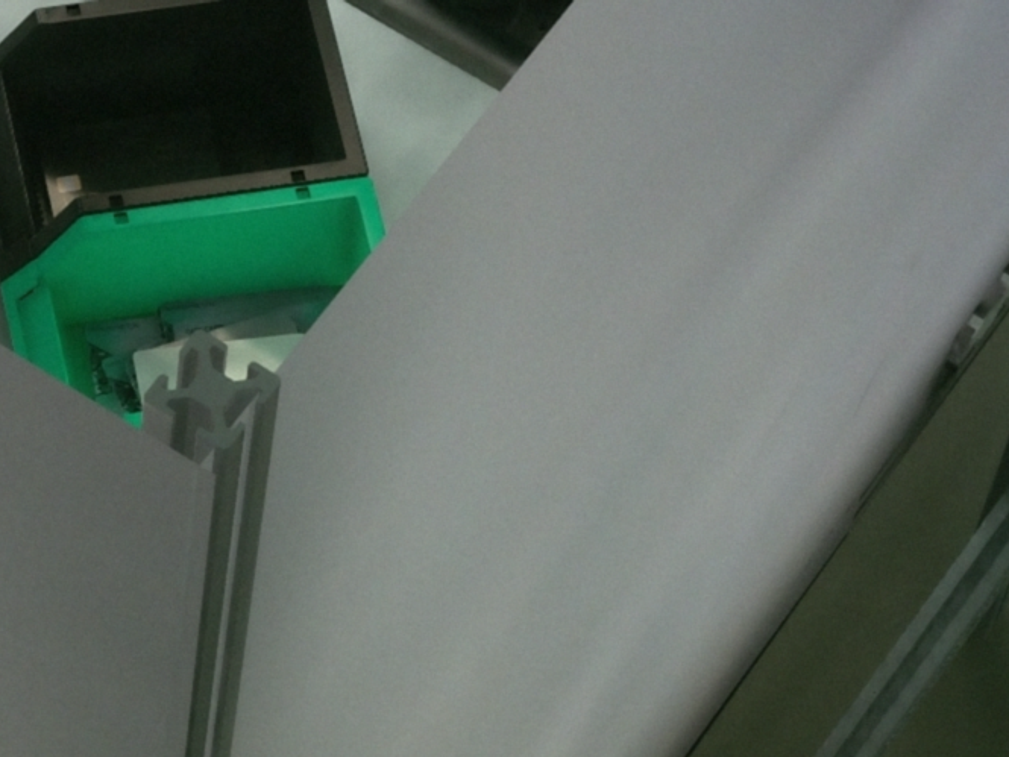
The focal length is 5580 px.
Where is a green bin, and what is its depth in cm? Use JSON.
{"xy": [100, 281], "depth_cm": 268.6}
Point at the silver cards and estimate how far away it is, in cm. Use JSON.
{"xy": [129, 336], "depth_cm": 270.8}
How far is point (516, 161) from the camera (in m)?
1.749
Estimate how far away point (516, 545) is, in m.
2.076
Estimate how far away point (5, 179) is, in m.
2.708
